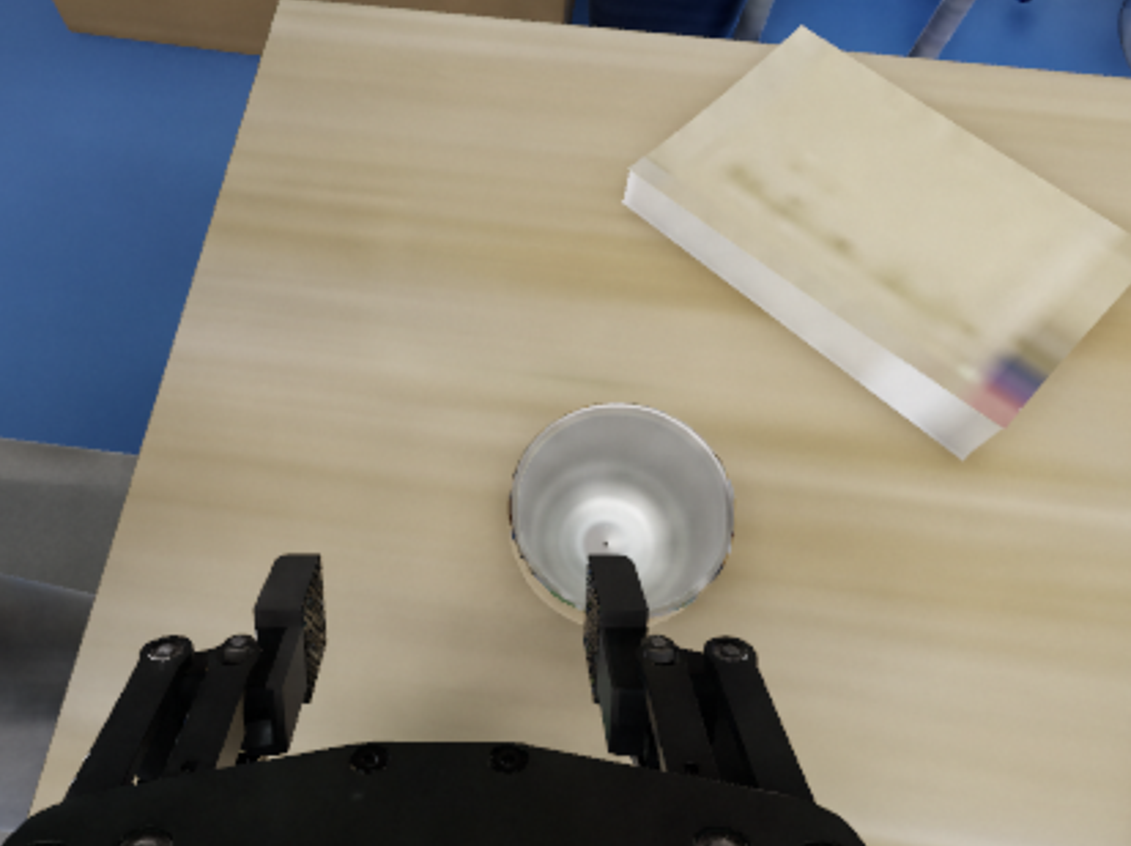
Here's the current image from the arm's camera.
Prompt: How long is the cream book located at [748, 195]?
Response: About 18.8 cm

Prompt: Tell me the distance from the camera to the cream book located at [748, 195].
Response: About 41.4 cm

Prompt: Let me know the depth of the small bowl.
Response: About 37.3 cm

